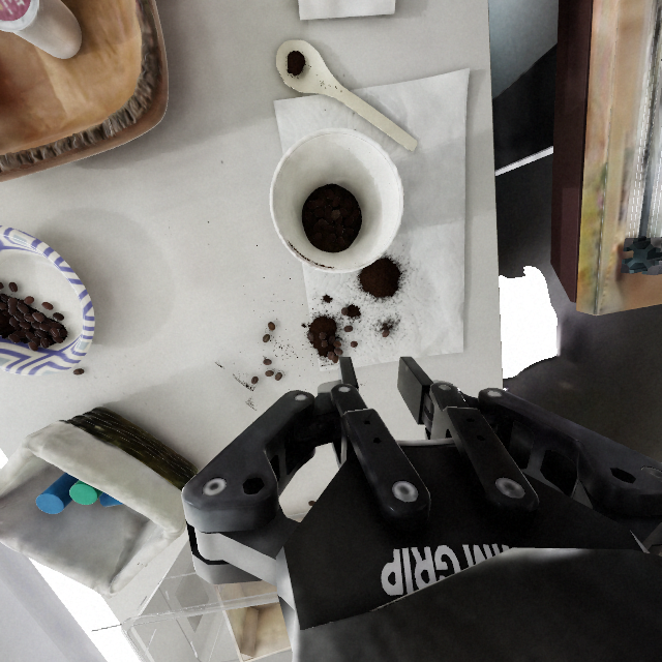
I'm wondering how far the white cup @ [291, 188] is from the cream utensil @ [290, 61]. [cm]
approximately 13.3cm
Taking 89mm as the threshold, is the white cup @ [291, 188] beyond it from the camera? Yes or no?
yes
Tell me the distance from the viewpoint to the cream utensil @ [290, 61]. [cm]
approximately 25.0cm
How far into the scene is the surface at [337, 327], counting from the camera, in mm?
approximately 330mm
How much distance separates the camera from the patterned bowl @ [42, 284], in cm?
approximately 30.5cm
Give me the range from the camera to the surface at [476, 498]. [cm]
approximately 7.2cm
